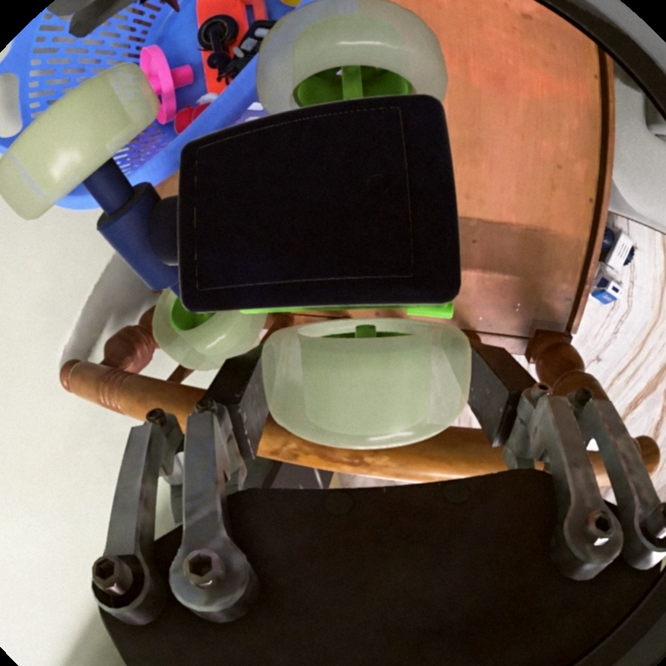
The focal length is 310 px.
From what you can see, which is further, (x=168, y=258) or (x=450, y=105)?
(x=450, y=105)

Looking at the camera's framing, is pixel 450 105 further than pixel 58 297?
No

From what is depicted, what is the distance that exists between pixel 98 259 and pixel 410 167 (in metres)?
0.58

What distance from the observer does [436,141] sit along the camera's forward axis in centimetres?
7.5

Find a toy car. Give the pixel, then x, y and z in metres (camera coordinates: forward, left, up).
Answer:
(275,233), at (0.089, 0.017, 0.030)

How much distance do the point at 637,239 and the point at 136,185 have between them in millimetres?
1109

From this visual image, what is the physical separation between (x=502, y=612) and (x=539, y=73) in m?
0.52

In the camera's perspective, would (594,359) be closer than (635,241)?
No

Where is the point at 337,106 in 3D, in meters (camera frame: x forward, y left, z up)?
(0.080, -0.001, 0.071)

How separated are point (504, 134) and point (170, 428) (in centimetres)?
46.7

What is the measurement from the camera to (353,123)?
0.08 metres

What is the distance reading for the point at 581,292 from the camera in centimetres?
37.1

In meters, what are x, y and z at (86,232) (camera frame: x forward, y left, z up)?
(0.399, 0.426, 0.181)

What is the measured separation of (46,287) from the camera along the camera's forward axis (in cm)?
34.1

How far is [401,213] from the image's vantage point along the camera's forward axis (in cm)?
8.0

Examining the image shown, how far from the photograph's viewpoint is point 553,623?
0.76 inches

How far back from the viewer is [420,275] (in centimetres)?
8.2

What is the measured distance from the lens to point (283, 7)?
269 millimetres
